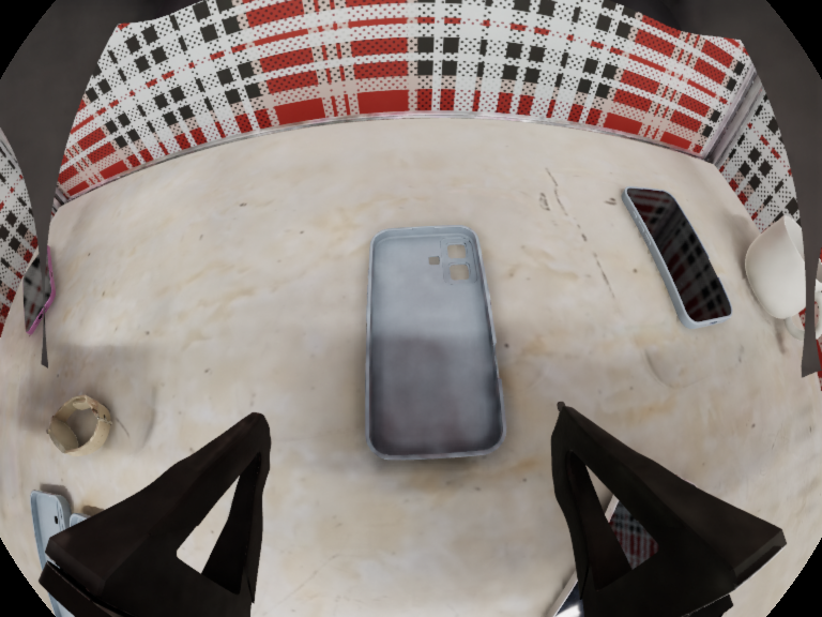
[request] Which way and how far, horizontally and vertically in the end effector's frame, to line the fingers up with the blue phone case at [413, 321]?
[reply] Right 0.1 centimeters, then down 1.7 centimeters.
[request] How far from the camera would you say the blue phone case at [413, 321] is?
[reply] About 19.7 centimeters.
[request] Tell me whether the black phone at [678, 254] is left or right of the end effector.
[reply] Right.
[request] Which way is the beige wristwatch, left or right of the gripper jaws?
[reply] Left.
